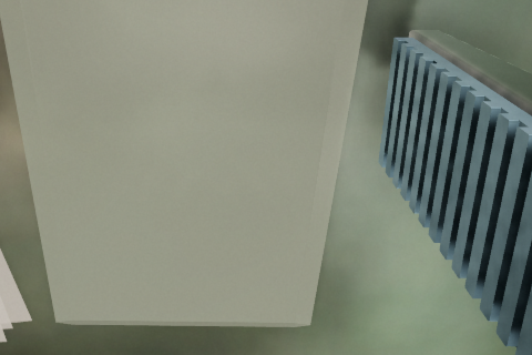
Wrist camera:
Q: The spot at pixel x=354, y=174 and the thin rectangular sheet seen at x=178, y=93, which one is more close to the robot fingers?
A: thin rectangular sheet seen at x=178, y=93
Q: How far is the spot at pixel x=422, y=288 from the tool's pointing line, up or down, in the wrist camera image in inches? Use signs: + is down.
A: +2.2
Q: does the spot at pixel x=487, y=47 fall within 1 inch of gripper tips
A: No.
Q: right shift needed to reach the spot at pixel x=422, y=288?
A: Yes.
